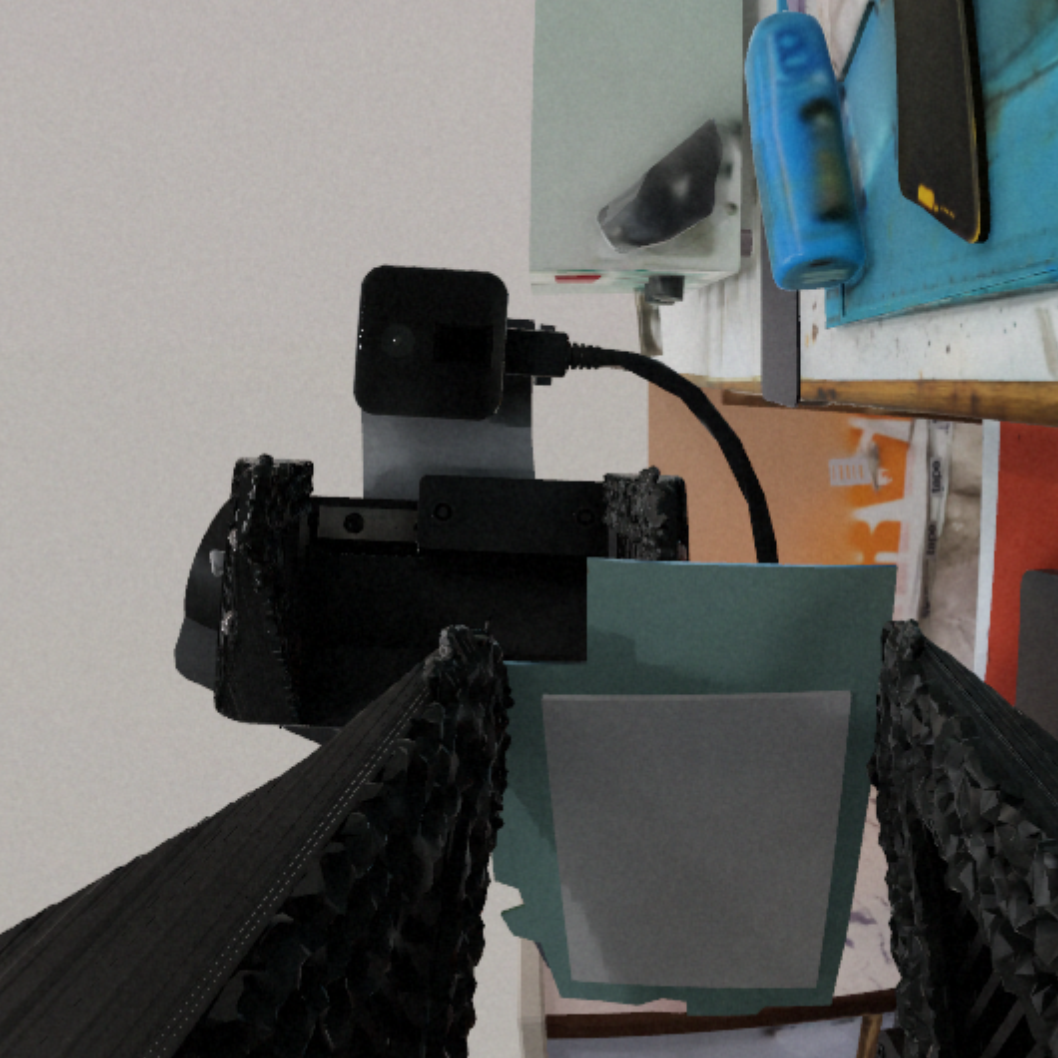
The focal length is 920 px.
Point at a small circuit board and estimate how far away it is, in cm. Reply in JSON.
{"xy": [671, 821], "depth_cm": 10.3}
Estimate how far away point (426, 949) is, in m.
0.077
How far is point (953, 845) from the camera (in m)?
0.069
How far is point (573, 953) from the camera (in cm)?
10.7
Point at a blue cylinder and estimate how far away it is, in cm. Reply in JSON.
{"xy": [807, 214], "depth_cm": 35.4}
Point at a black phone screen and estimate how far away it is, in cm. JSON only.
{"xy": [929, 6], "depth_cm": 27.5}
